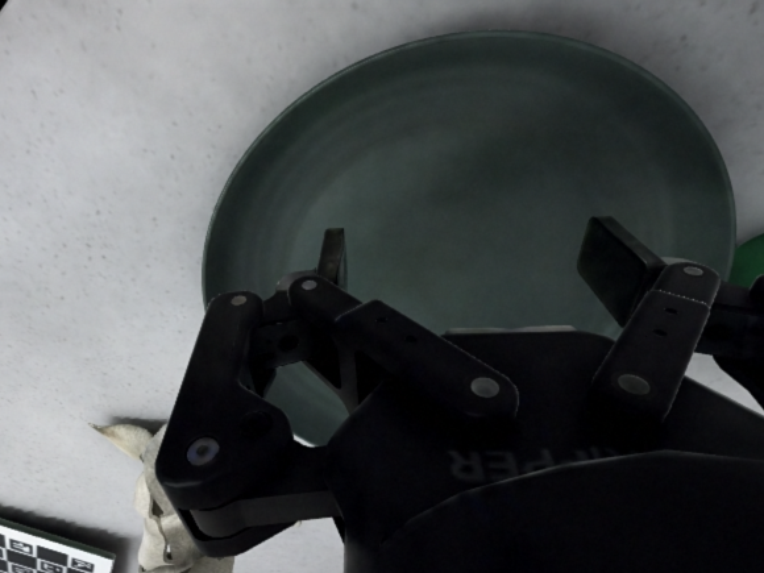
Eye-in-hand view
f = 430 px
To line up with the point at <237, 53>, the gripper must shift left.
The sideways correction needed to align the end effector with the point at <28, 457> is thirteen inches to the left.
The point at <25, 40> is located eight inches from the end effector's fingertips.
